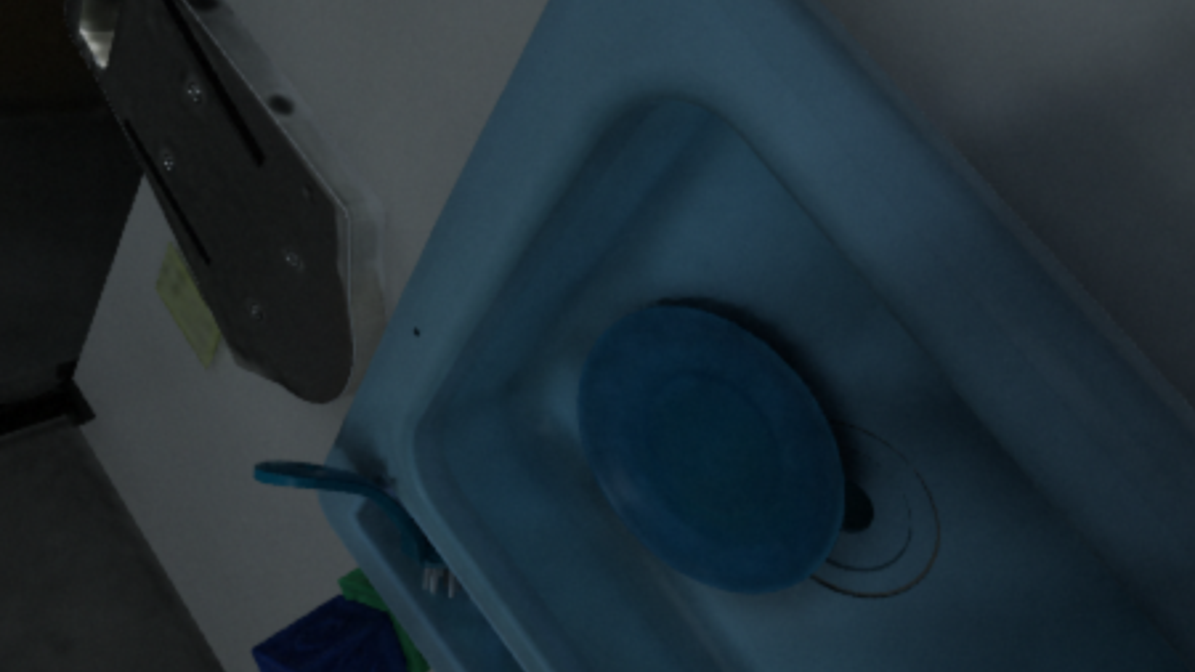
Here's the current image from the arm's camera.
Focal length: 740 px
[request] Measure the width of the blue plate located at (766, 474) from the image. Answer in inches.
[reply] 3.8
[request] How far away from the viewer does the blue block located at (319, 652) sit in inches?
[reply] 15.1
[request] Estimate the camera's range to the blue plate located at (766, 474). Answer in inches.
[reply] 8.9
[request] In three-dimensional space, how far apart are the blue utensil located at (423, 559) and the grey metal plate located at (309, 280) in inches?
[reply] 7.8
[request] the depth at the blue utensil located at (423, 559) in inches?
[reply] 10.2
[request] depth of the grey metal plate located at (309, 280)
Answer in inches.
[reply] 15.1
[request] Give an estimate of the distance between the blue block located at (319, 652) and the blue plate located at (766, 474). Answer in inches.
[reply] 11.4
